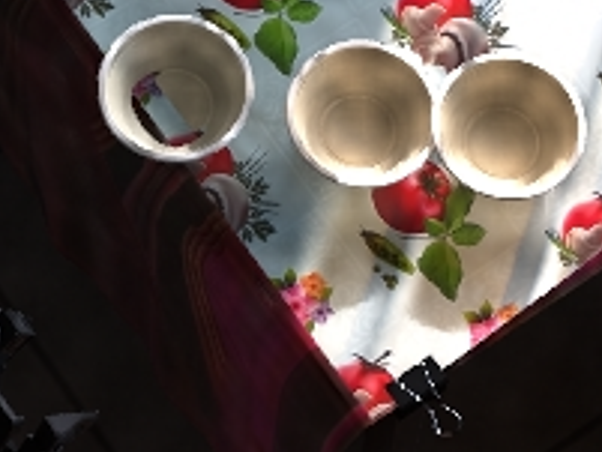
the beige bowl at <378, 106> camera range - 12 ft
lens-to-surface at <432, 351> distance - 12 ft
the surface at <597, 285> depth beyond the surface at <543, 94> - 2 ft
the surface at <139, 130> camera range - 12 ft
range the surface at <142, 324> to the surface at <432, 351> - 2 ft
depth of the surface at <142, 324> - 14 ft
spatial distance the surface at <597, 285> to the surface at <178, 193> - 3 ft
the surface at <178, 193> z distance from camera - 12 ft
